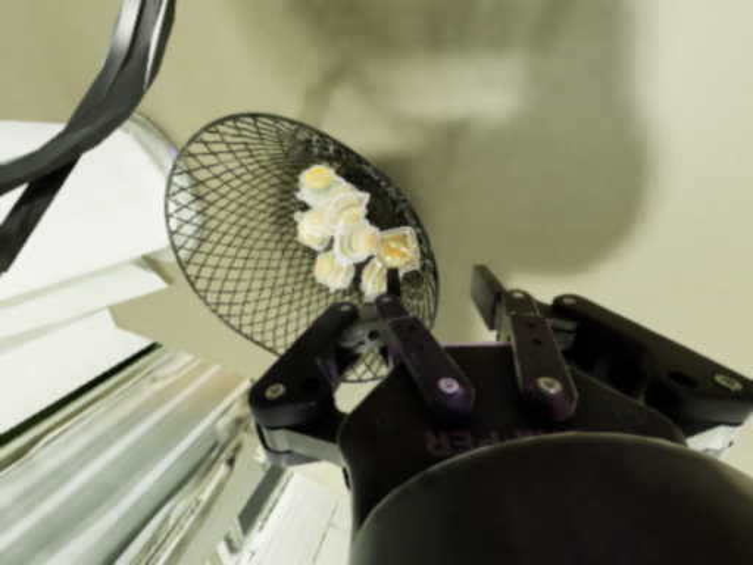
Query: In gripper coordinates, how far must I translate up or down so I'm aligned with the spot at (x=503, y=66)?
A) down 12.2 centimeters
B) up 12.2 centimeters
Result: B) up 12.2 centimeters
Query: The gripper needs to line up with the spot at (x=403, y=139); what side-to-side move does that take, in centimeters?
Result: Left 1.5 centimeters.
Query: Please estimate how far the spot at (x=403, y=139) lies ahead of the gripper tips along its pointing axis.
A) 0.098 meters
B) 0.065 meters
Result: A) 0.098 meters
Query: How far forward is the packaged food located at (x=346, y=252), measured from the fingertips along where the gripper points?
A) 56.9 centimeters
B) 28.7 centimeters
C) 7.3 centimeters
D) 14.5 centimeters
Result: C) 7.3 centimeters
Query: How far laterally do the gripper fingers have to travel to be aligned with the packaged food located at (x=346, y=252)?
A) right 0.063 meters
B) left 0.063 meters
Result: B) left 0.063 meters
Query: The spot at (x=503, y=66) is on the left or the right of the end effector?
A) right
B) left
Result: A) right
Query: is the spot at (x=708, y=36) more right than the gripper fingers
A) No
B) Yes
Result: B) Yes
